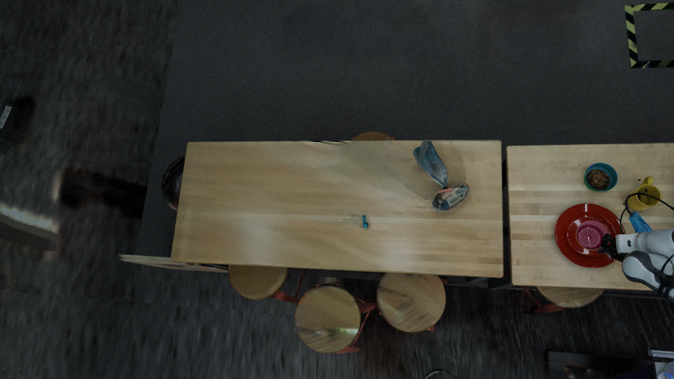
What depth does the camera see pixel [636, 288] at?
Answer: 1.76 metres
Along the camera's optical axis, how much farther is pixel [518, 350] than the blue bowl seen at [609, 171]?
Answer: 0.78 metres
Which is nearest the camera out of pixel [466, 320] and pixel [511, 226]?
Answer: pixel [511, 226]
distance camera the stool seen at [420, 301]
Answer: 2.20 metres
how far is it the stool seen at [420, 301] to the blue bowl seen at [609, 171]
Answer: 1.00 metres
Q: distance between pixel [518, 350] and pixel [511, 226]?
Answer: 1.12 metres
What's the camera's distance to pixel [391, 100]?
Answer: 3.17 metres
Looking at this photo, what's the depth of pixel [621, 126]?
Answer: 2.86 metres
